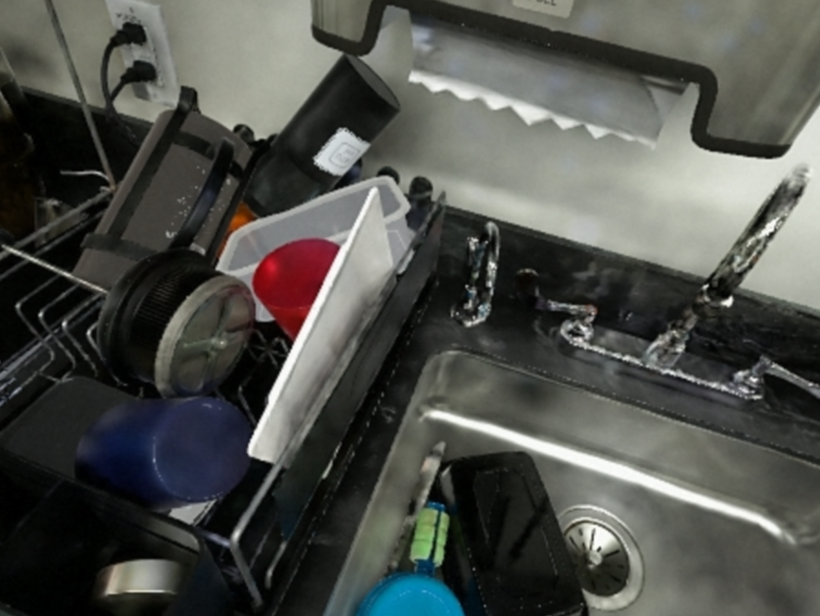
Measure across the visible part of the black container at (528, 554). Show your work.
Physical size ~ 14.2 cm
Edge pixels: (444, 575), (564, 535)
Size in pixels = sqrt((564 - 444)**2 + (575 - 535)**2) = 126 px
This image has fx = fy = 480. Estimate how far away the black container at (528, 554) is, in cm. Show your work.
Distance = focal length * physical size / size in pixels = 480 * 14.2 / 126 = 54.1 cm
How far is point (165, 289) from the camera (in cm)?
30.8
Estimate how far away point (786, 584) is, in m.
0.583
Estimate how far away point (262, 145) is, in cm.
47.2
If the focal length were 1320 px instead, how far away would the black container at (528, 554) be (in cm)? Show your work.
Distance = focal length * physical size / size in pixels = 1320 * 14.2 / 126 = 148.8 cm
